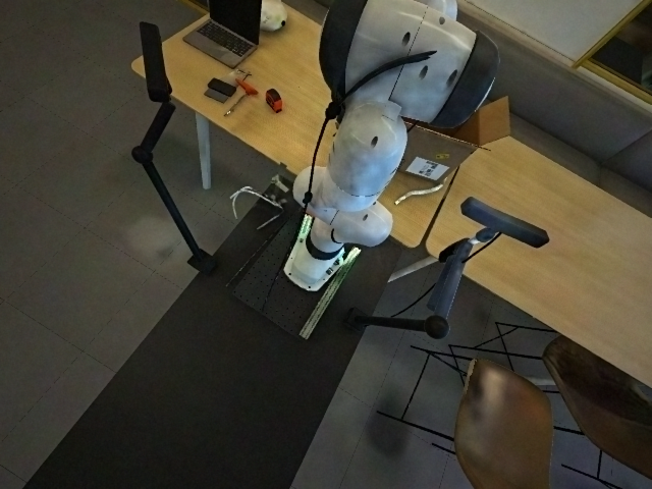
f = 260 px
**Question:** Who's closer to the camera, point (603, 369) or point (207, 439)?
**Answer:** Point (207, 439)

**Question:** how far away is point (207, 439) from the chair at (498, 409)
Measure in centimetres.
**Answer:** 120.8 centimetres

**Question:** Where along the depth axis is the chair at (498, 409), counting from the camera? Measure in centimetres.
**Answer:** 115.1 centimetres

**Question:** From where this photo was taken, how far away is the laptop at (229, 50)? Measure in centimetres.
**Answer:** 124.9 centimetres

